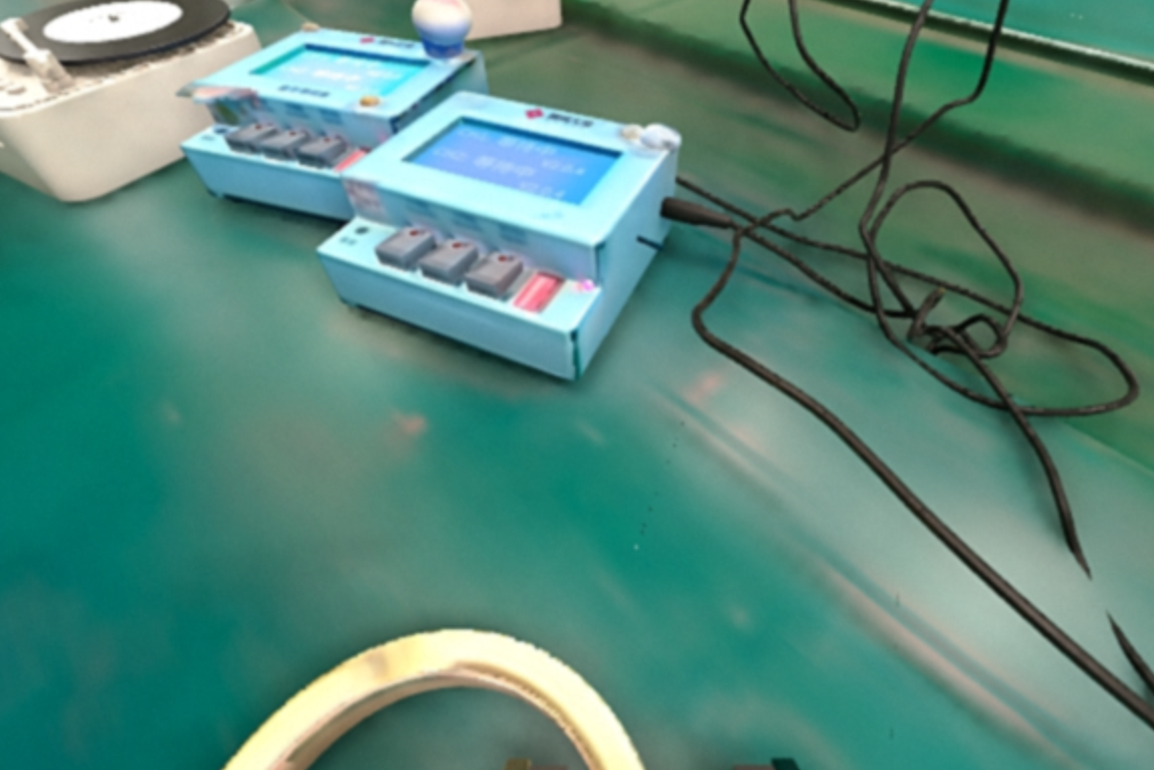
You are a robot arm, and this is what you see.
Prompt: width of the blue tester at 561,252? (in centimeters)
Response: About 11.1 centimeters.

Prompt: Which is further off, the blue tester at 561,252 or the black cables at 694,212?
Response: The black cables.

